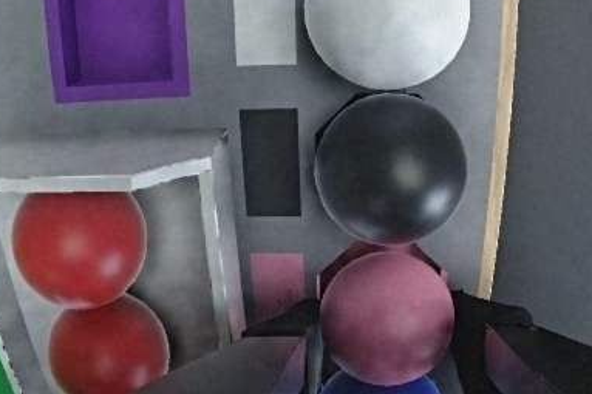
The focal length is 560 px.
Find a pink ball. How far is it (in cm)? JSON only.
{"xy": [407, 336], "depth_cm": 10.7}
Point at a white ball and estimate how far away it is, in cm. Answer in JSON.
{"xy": [401, 31], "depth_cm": 8.5}
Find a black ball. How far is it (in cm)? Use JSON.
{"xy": [368, 158], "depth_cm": 9.5}
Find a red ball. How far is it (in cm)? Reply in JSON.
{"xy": [105, 244], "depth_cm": 9.9}
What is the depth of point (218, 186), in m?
0.106
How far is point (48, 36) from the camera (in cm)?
10.4
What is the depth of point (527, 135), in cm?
15.4
